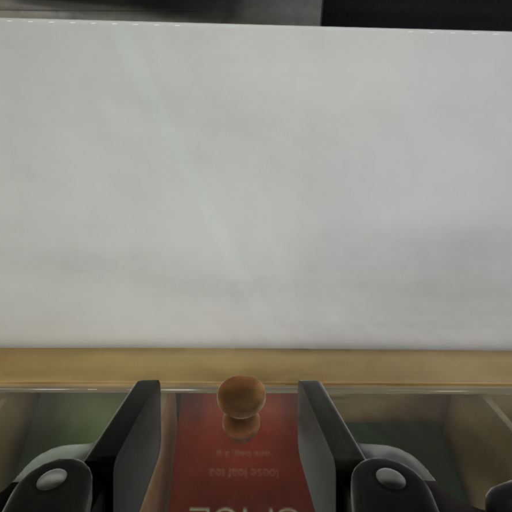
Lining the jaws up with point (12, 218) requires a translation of 9.5 centimetres to the left and 5.9 centimetres up.
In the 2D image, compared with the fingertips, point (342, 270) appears higher.
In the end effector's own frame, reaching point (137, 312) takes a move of 4.4 centimetres to the left, 1.5 centimetres up and 6.0 centimetres forward.
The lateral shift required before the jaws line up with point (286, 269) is 2.6 centimetres to the right.
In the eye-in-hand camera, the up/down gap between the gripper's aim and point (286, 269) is 3.6 centimetres up.
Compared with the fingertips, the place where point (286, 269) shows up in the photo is higher.
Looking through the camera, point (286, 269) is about 15.4 centimetres away.
